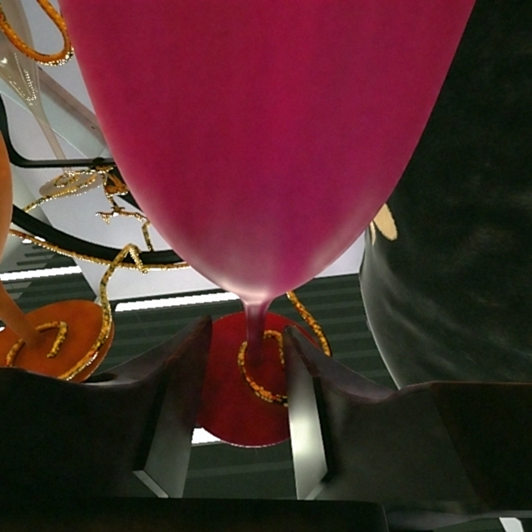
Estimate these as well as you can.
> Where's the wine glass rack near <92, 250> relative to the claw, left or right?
left
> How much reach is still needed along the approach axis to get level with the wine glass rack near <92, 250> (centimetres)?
10.4
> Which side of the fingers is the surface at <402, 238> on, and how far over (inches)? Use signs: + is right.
4.0
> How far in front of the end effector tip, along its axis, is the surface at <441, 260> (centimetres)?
4.4
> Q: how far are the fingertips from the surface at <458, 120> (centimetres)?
13.6
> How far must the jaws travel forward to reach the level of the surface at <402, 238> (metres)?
0.074
